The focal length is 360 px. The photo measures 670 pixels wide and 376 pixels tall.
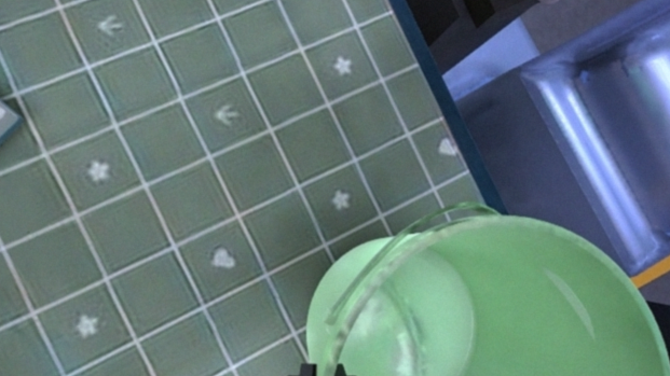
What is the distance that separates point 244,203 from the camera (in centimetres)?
25.8

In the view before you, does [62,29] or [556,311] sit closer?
[556,311]

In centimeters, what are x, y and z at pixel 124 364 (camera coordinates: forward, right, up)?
(22.9, -14.3, -12.0)

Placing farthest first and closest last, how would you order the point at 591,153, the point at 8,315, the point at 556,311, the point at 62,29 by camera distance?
1. the point at 591,153
2. the point at 62,29
3. the point at 8,315
4. the point at 556,311

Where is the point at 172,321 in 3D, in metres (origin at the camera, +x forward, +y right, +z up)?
(0.239, -0.114, -0.093)

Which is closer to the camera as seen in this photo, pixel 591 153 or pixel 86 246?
pixel 86 246

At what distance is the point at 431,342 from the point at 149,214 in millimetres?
215

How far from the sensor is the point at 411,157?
292mm

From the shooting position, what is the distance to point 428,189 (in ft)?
0.960

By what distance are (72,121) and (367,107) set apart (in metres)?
0.214

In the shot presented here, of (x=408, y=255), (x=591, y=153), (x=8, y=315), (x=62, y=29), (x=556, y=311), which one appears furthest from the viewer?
(x=591, y=153)

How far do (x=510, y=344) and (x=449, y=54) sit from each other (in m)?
0.344

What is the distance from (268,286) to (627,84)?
14.07 inches

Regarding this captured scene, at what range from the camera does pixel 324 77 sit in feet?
0.923

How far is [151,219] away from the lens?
0.794 ft

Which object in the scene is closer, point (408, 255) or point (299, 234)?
point (408, 255)

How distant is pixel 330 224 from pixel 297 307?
6.6 centimetres

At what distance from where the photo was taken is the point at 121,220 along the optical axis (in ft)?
0.779

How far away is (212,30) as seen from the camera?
0.264 meters

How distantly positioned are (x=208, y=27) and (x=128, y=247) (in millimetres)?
171

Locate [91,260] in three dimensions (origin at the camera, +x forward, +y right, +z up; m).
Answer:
(0.230, -0.167, -0.049)

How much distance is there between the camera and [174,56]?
0.841 ft

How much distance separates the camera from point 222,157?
0.257m
